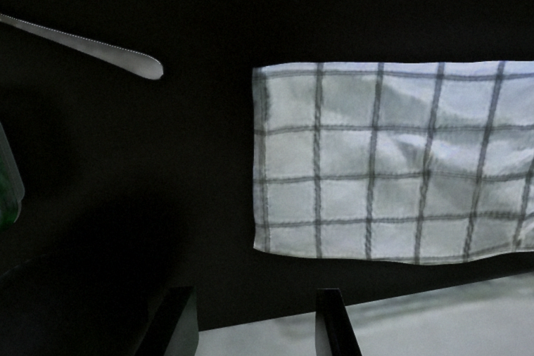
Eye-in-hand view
**Along the approach direction, how far must the gripper still advance to reach the green lidded container near column 0, row 138?**
11.0cm

**how far do my fingers have to go to hit the white checkered towel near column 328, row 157, each way**
4.3cm to the right; 1.8cm up; 12.2cm forward

**Point column 158, row 157 — how far ahead of the fingertips along the approach axis?**
12.4cm

**left/right distance from the fingertips to the green lidded container near column 0, row 138**
17.0cm to the left

